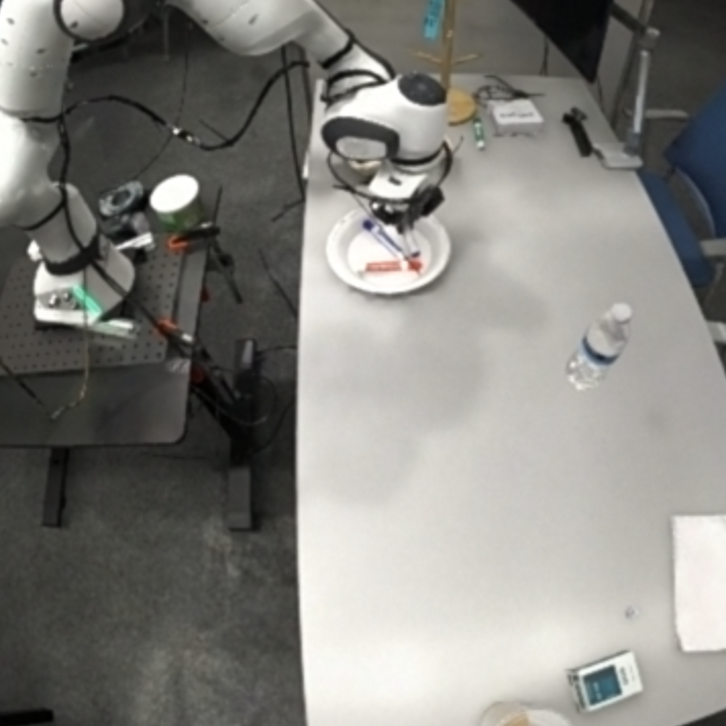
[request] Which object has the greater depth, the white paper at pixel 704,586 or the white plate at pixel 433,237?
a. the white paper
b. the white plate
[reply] b
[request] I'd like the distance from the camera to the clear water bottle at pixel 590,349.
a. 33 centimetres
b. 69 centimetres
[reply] b
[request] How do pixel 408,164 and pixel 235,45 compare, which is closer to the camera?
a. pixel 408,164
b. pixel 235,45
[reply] b
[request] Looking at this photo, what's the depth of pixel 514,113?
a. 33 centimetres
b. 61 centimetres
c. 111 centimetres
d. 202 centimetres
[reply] c
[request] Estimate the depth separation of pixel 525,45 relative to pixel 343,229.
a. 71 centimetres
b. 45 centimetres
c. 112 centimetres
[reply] a
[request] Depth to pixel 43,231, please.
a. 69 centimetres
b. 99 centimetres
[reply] a
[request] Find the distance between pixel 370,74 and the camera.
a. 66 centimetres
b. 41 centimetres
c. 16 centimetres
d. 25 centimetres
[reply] a
